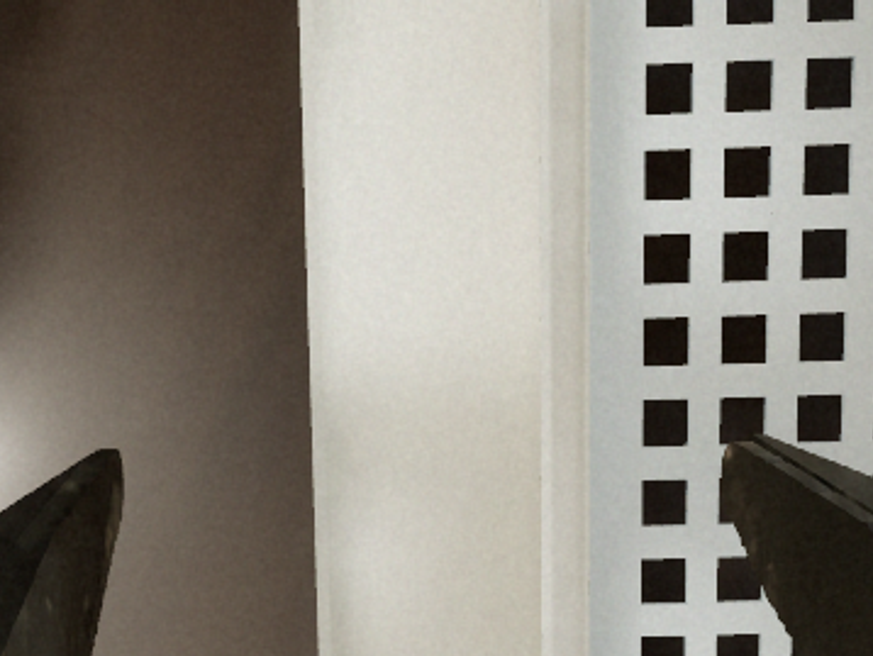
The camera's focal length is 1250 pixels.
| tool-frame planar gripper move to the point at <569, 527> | Right 1.8 centimetres, down 1.1 centimetres |
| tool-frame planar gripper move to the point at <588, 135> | Right 2.3 centimetres, up 2.9 centimetres |
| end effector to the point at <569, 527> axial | 0.5 centimetres |
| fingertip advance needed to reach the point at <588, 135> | 3.6 centimetres |
